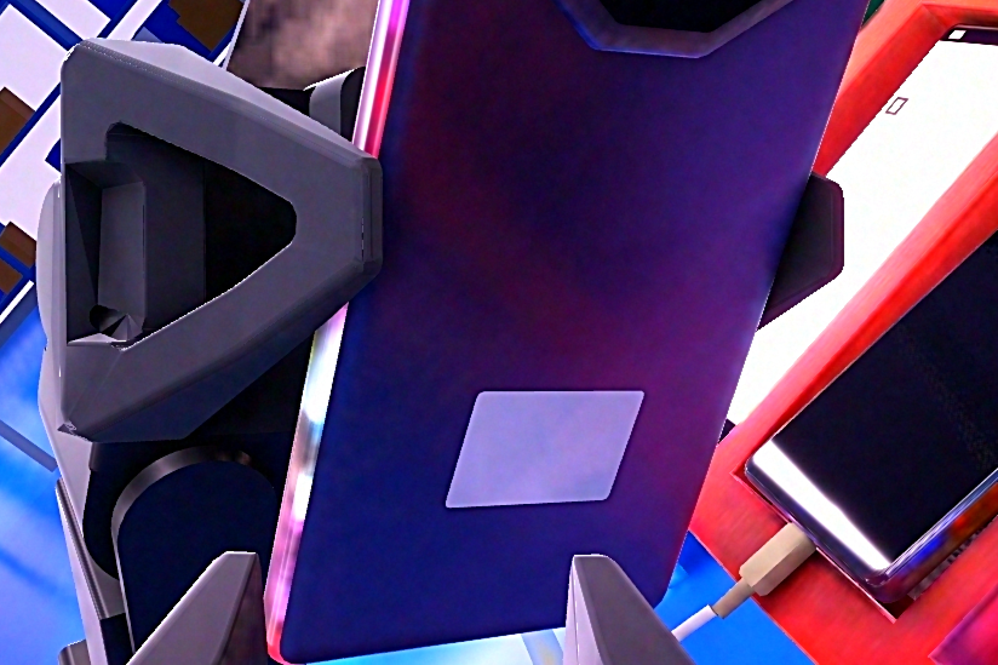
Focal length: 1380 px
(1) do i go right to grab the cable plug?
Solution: Yes
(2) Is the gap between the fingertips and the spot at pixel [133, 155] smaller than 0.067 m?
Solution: No
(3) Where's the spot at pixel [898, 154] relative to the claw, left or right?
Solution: From the hand's current position, the spot at pixel [898, 154] is to the right.
